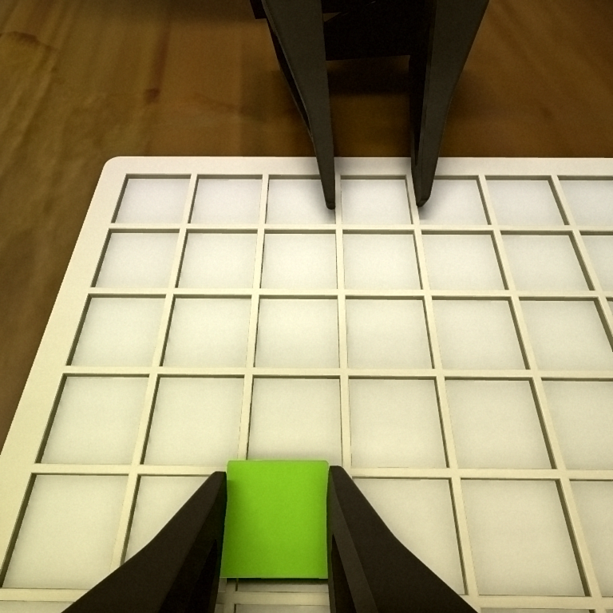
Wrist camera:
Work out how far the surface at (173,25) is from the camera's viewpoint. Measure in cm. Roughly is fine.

26 cm

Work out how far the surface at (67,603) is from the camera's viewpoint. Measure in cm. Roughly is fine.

11 cm

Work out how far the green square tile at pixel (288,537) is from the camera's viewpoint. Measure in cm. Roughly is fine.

11 cm

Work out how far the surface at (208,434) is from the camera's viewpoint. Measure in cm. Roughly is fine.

13 cm

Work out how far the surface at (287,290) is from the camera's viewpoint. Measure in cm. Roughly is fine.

16 cm

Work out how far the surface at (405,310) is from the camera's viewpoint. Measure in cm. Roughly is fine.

15 cm

